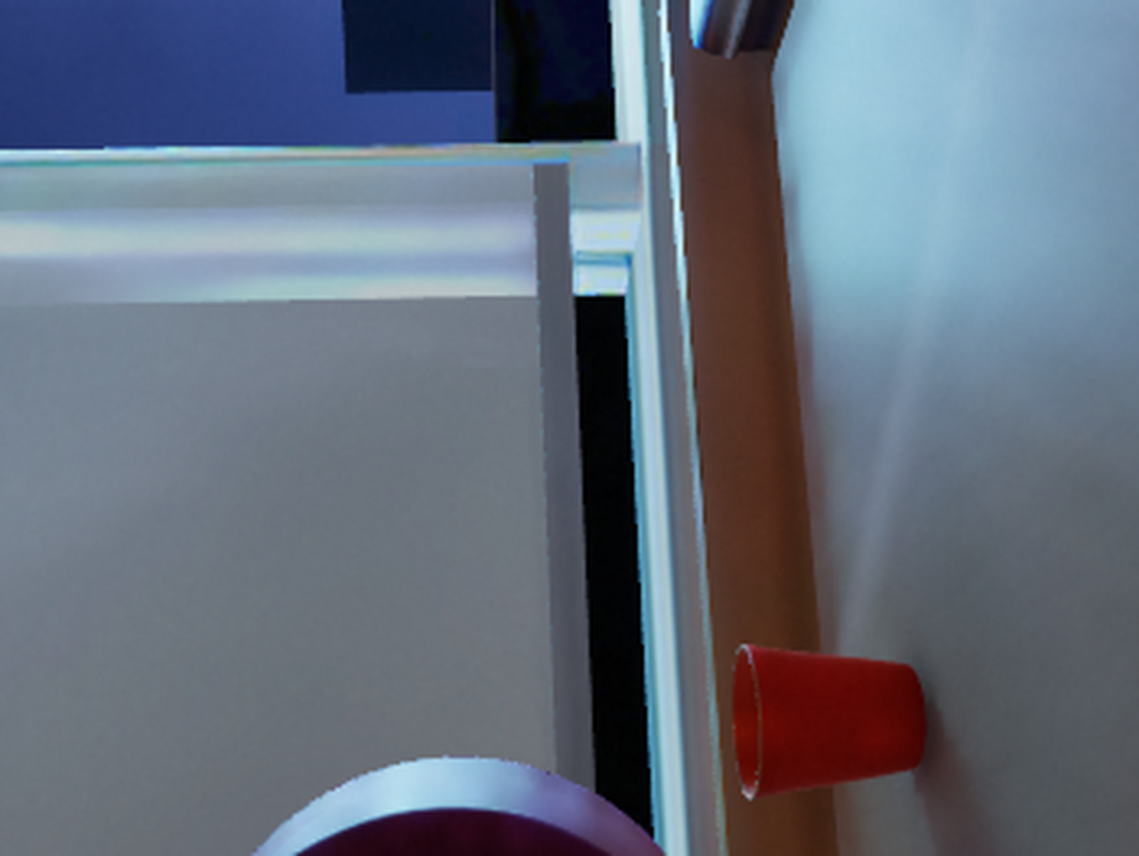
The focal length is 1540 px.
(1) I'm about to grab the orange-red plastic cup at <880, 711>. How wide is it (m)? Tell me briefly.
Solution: Around 0.062 m, I'd say.
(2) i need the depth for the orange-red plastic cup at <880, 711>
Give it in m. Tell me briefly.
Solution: The depth is 0.735 m.
